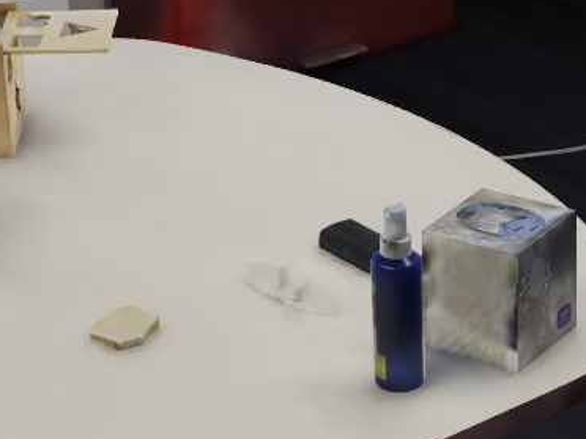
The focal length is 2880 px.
How far is the surface at (370, 411) from where the picture was taken?
=> It's about 2.78 metres away.
How far does the camera sit from the blue spray bottle seen at (388, 290)?
=> 2.76 metres from the camera.
Can you tell how far the tissue box seen at (514, 258) is from the camera?
=> Roughly 2.79 metres from the viewpoint.
